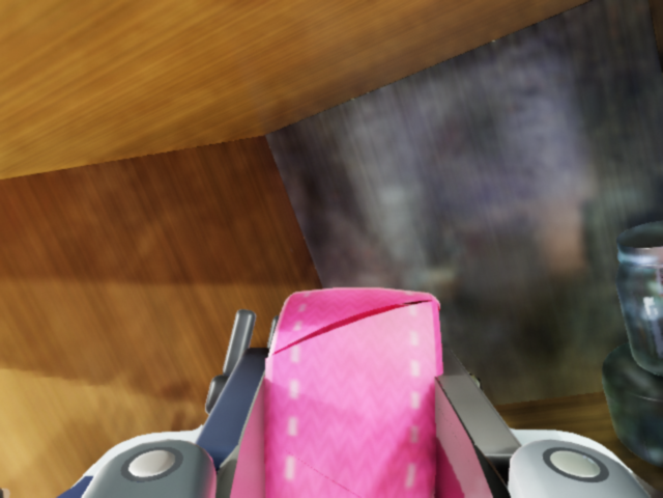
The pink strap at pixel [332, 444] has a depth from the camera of 0.070 m.
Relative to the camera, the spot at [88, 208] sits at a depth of 0.232 m.
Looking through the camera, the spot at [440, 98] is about 0.394 m away.
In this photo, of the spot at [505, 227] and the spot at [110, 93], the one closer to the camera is the spot at [110, 93].
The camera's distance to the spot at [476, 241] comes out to 0.424 m.
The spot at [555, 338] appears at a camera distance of 0.431 m.
